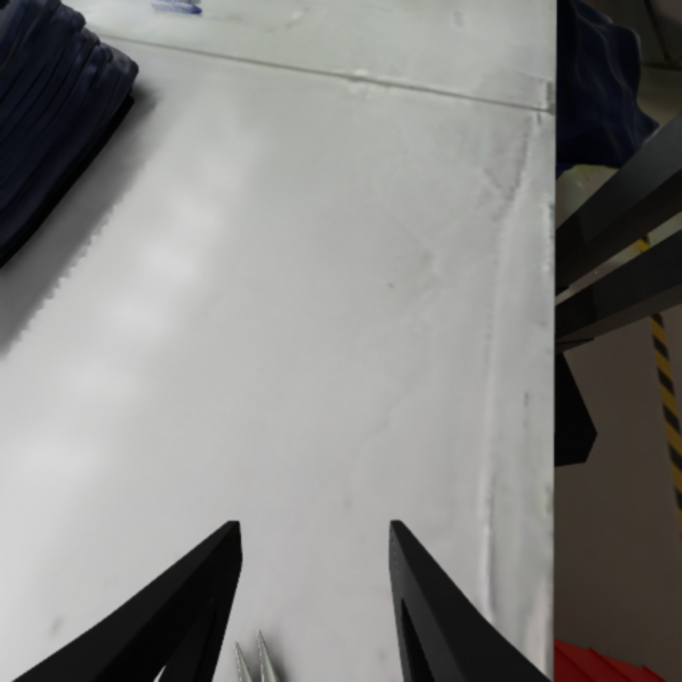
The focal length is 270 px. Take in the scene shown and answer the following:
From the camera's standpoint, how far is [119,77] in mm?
310

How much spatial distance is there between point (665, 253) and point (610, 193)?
0.301 ft

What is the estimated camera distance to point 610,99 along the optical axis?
609mm

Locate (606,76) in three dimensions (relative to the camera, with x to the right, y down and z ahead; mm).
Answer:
(613, -610, 620)

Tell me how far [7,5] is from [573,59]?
880 mm

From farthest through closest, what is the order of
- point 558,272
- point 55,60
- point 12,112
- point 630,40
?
point 630,40
point 558,272
point 55,60
point 12,112

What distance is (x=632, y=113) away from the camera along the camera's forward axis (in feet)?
2.106

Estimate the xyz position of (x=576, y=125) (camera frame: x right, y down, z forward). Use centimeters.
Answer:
(49.8, -45.6, 56.9)

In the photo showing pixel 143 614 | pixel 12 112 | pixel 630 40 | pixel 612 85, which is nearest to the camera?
pixel 143 614

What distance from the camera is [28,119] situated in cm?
24.6

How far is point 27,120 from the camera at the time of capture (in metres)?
0.245

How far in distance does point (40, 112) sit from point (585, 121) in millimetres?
901

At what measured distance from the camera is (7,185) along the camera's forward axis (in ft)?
0.781

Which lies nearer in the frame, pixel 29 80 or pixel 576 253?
pixel 29 80

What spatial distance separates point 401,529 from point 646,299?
385mm

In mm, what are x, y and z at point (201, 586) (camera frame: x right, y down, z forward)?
(-27, 47, 52)

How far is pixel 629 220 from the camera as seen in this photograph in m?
0.305

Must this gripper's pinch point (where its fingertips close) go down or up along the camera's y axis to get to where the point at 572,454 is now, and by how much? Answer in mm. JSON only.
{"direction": "down", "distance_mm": 238}

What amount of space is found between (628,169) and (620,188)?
0.017 meters

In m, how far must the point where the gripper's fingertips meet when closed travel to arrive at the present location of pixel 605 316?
0.421

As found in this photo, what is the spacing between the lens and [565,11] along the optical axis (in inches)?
21.88

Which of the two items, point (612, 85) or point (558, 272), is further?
point (612, 85)

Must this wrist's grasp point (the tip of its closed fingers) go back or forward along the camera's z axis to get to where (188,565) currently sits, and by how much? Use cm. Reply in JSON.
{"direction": "back", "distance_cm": 2.1}

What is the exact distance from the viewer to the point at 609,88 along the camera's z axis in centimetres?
61.1

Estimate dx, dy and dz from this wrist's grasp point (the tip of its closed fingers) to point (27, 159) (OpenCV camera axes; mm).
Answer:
(-282, -221, 175)

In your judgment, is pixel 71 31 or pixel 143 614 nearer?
pixel 143 614

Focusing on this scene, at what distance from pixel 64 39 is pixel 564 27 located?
0.855m
